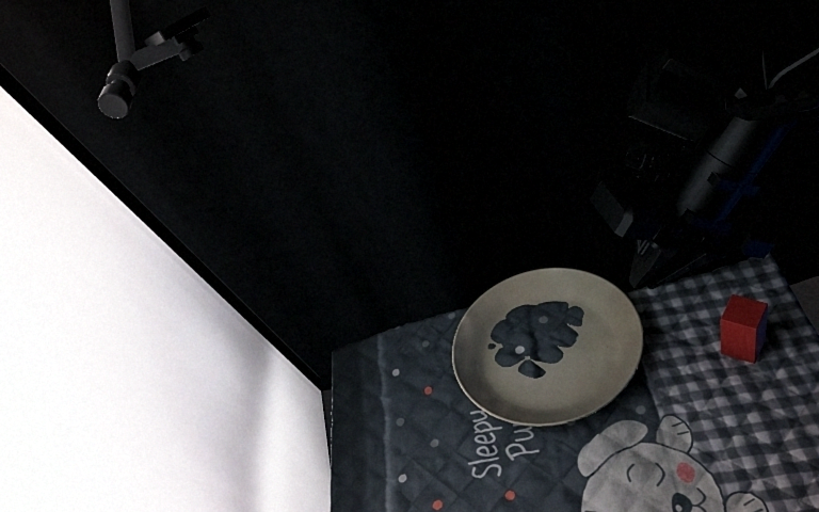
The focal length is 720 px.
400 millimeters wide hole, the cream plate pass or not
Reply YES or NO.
YES.
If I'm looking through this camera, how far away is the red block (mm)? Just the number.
653
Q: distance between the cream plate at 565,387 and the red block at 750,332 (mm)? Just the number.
180
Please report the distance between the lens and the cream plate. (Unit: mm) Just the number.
726
